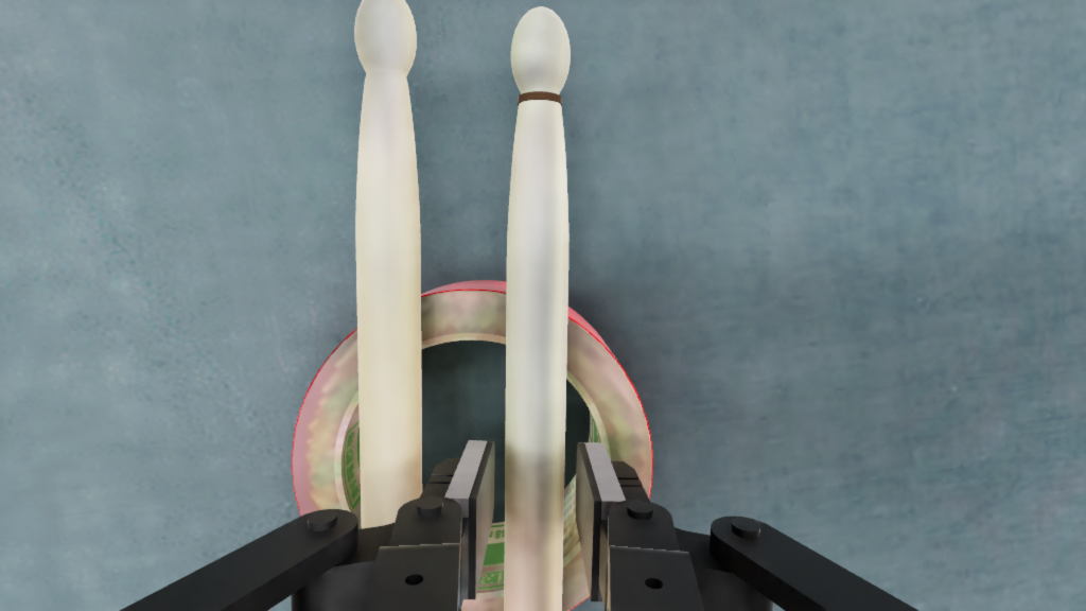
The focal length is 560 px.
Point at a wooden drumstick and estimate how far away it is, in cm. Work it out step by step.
Position in the image: (382, 404)
Edges: (356, 264), (420, 263)
Size in the image = √((420 − 356)² + (264 − 263)²) = 64 px
Actual size ≈ 1.6 cm
Depth = focal length × actual size ÷ size in the image = 560 × 1.6 ÷ 64 = 14.0 cm
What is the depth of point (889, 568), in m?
0.210
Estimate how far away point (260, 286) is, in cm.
19.6
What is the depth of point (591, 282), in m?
0.198
